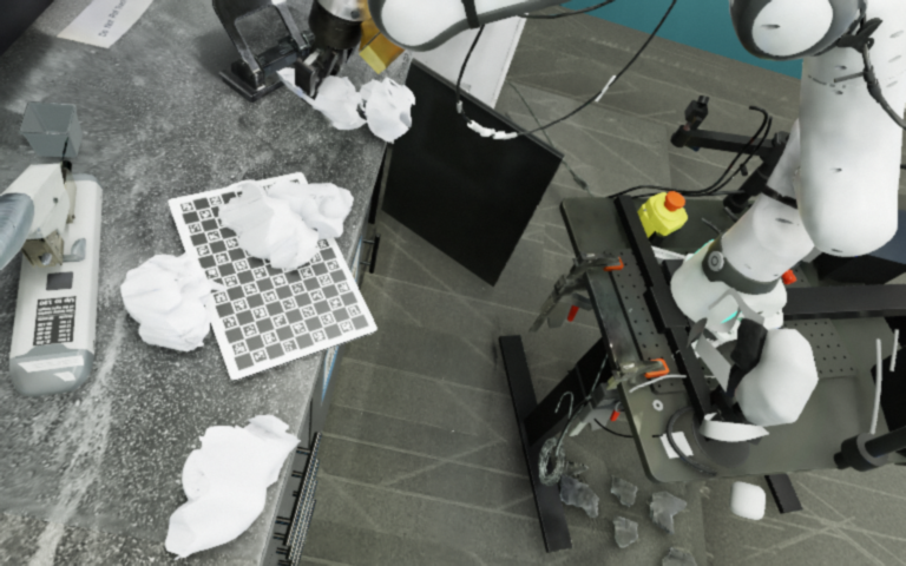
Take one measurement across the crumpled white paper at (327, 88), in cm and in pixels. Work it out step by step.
Physical size ~ 6.0 cm
Opposite edges: (312, 107), (338, 76)
Apparent size = sqrt((338 - 312)**2 + (107 - 76)**2) = 40 px
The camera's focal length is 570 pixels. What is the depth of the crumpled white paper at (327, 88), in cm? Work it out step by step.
Distance from the camera = focal length * physical size / apparent size = 570 * 6.0 / 40 = 85.5 cm
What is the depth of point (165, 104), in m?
0.95
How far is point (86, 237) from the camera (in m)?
0.77
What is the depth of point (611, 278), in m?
1.11
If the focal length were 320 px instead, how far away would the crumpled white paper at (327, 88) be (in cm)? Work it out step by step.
Distance from the camera = focal length * physical size / apparent size = 320 * 6.0 / 40 = 48.0 cm
